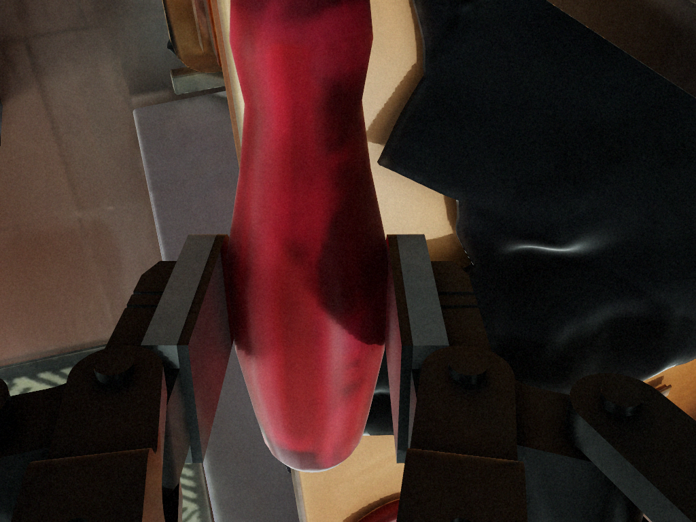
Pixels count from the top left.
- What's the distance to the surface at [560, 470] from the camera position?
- around 9.2 centimetres
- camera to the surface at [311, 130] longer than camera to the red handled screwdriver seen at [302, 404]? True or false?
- false
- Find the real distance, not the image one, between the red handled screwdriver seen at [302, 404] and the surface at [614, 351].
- around 20.0 centimetres
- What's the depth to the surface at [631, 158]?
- around 25.9 centimetres
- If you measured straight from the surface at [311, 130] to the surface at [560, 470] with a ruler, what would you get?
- around 5.8 centimetres
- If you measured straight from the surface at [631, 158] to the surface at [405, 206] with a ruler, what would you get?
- around 7.9 centimetres
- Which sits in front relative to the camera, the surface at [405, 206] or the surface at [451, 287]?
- the surface at [451, 287]
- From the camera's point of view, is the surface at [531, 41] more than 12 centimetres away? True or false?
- true
